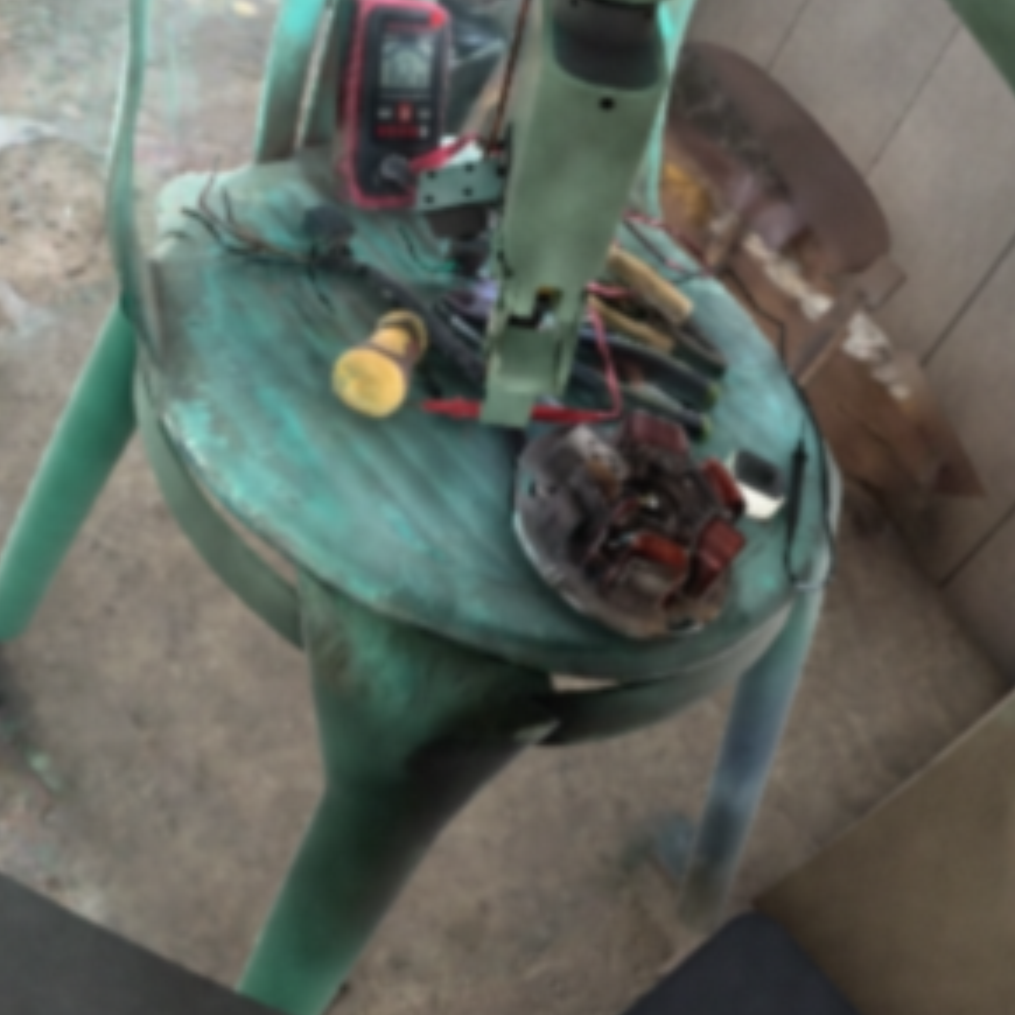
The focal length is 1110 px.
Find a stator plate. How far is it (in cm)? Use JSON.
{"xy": [638, 484], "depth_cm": 52.3}
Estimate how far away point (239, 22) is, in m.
1.750
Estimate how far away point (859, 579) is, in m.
1.228
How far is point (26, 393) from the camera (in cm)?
101.3
